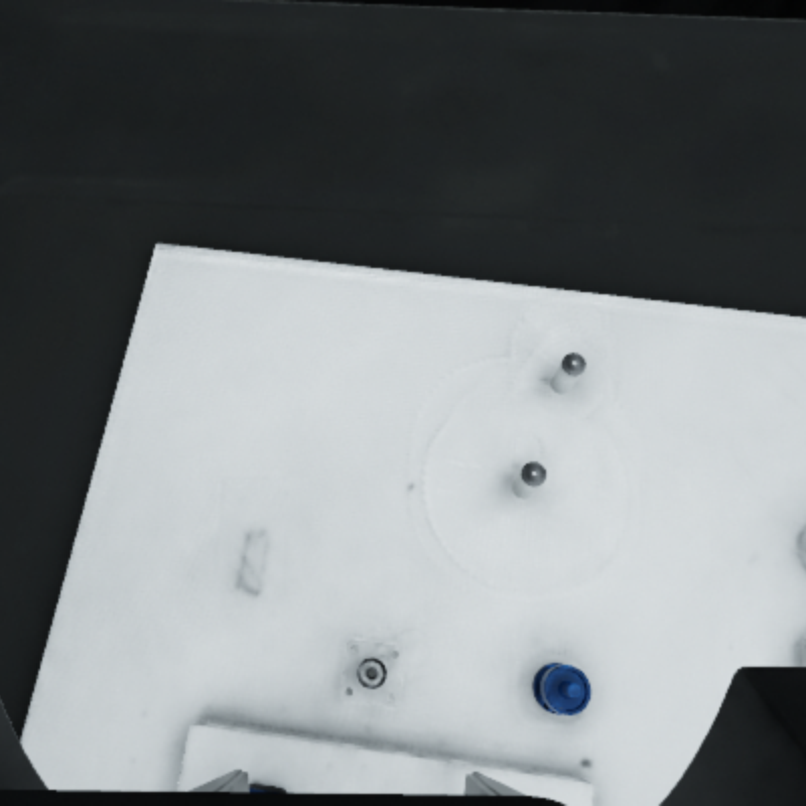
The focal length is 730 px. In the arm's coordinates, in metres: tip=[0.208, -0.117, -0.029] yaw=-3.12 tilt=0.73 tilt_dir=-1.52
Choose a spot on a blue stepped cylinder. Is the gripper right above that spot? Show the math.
Blue stepped cylinder: at (573, 684)
Going straight down, the gripper lands at: (363, 754)
Gap right in the image: about 0.057 m
Gap up in the image: about 0.020 m
Image right, in the arm's axes = (cos(yaw), sin(yaw)) = (cos(-3.12), sin(-3.12)) = (-1.000, -0.022)
Image up, in the arm's axes = (-sin(yaw), cos(yaw)) = (0.022, -1.000)
Move = gap right * image right + gap up * image up = 0.057 * (-1.000, -0.022) + 0.020 * (0.022, -1.000) = (-0.057, -0.021) m
New position = tip + move = (0.208, -0.117) + (-0.057, -0.021) = (0.151, -0.138) m
Distance to move = sqrt((-0.057)^2 + (-0.021)^2) = 0.061 m
Lined up (within 0.02 m)? 0.061 >= 0.02, so no
